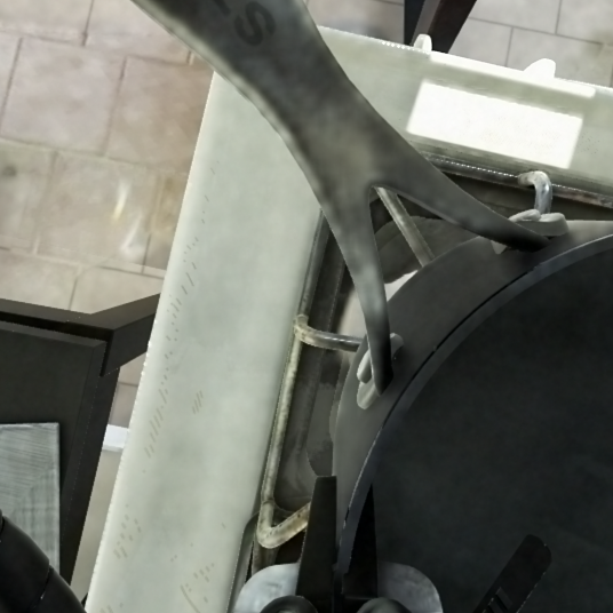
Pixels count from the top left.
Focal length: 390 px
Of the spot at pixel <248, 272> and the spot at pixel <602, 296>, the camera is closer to the spot at pixel <602, 296>.
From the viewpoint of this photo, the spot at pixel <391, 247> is 10 in away.
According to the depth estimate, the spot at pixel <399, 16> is 38 in from the camera.
